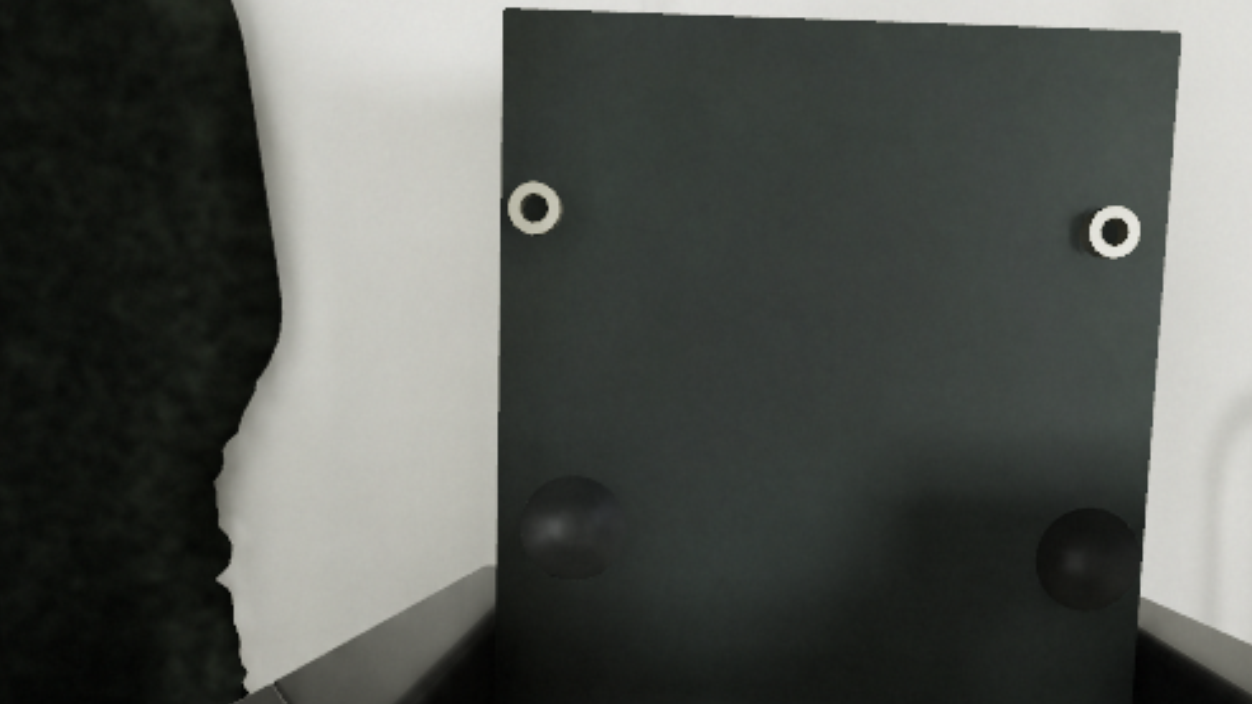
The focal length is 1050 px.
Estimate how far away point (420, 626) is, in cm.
8.8
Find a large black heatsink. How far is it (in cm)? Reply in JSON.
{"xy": [859, 224], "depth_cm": 8.9}
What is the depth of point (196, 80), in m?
0.133
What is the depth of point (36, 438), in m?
0.137
